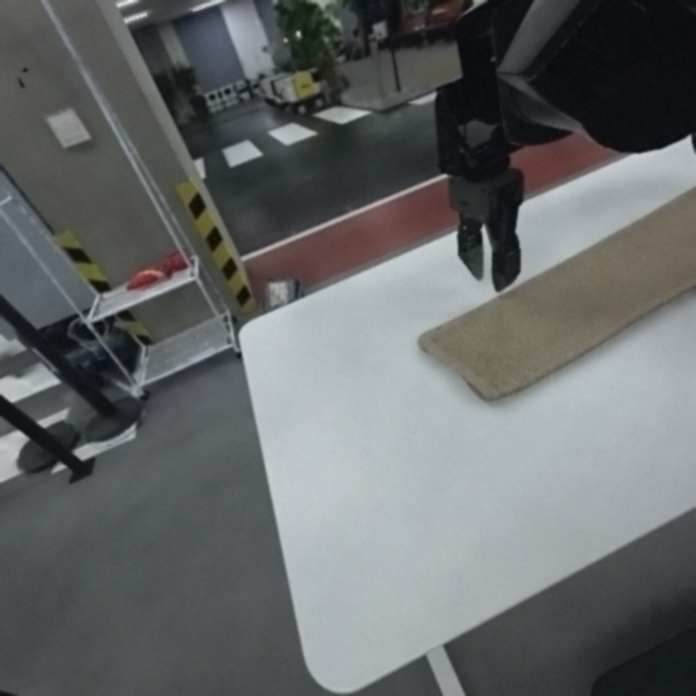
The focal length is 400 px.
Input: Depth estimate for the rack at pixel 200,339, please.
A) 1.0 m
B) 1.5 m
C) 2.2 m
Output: C
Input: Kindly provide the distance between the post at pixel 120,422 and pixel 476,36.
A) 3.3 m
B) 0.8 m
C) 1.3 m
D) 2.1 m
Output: D
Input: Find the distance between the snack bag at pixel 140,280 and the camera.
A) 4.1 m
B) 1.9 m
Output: B
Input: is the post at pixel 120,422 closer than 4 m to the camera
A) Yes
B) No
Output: A
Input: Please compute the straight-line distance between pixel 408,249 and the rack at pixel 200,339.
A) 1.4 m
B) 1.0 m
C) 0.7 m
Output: A
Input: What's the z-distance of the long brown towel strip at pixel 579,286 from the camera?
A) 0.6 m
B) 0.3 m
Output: A
